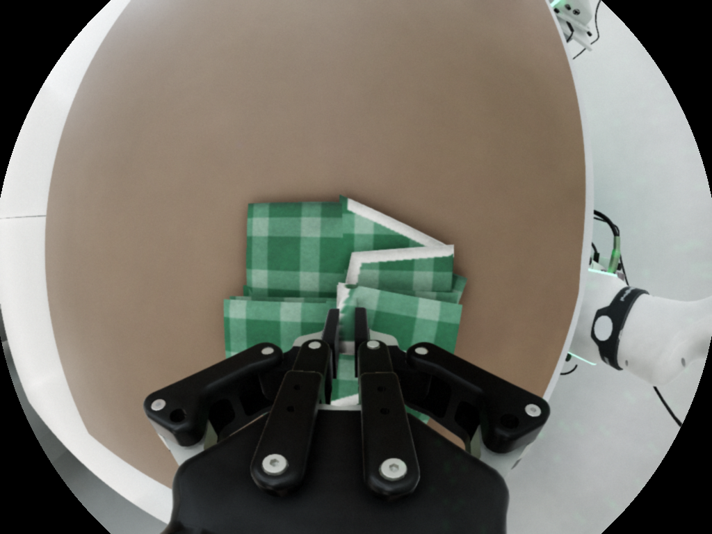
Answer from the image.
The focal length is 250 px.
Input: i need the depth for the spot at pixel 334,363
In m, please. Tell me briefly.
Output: Looks like 0.106 metres.
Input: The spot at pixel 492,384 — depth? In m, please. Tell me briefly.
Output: It's about 0.066 metres away.
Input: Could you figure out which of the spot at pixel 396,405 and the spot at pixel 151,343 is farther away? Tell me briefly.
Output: The spot at pixel 151,343 is the farther one.
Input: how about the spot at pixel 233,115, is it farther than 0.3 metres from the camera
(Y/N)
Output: N
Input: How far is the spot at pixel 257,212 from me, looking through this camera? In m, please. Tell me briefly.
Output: Its depth is about 0.179 metres.
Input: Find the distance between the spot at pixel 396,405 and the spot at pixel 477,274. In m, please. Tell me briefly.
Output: Estimated: 0.167 metres.
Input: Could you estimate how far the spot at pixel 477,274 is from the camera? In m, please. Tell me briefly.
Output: Approximately 0.195 metres.
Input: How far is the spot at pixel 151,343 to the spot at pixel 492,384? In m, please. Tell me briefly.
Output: ~0.301 metres
